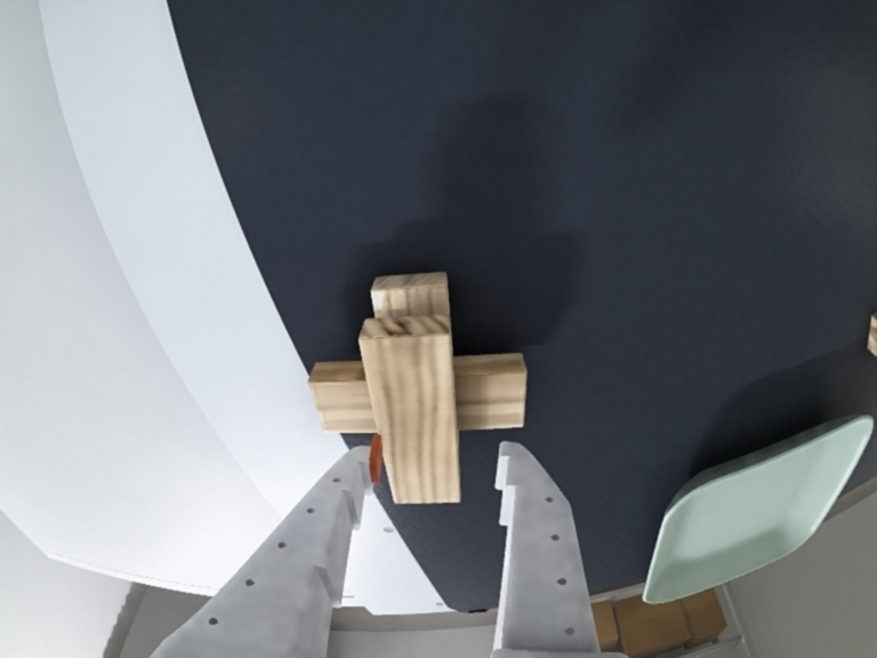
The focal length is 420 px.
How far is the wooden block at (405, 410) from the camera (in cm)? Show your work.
Physical span ≈ 2.2 cm
Endpoints: (373, 412), (455, 407)
Apparent span = √((455 - 373)² + (412 - 407)²) = 82 px
Distance from the camera = focal length · physical span / apparent span = 420 · 2.2 / 82 = 11.3 cm
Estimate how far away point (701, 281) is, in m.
0.12
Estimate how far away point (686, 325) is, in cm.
13.1
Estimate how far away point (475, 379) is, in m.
0.12
